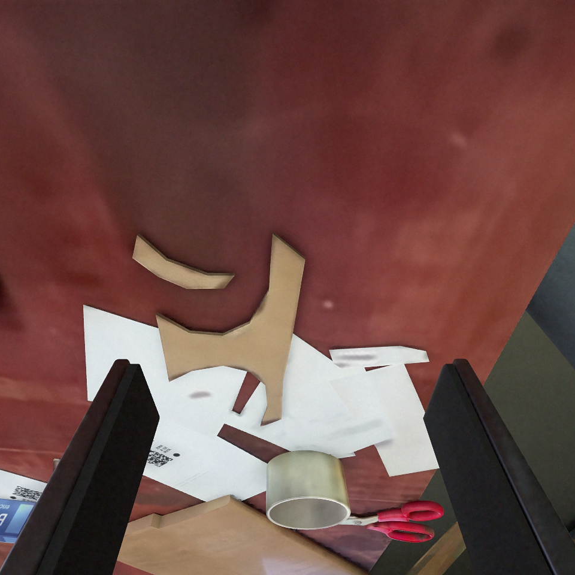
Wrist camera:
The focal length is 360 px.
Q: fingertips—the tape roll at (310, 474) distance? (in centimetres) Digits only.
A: 30.5
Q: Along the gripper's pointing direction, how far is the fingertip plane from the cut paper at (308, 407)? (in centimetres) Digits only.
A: 13.3
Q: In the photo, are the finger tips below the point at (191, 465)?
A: No
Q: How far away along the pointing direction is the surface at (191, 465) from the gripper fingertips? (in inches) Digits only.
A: 5.2
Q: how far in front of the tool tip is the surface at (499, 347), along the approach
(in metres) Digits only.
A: 0.135
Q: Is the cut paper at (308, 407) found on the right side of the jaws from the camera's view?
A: Yes
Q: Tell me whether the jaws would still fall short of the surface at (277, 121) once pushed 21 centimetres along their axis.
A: No
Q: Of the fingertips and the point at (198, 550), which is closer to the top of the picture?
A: The fingertips
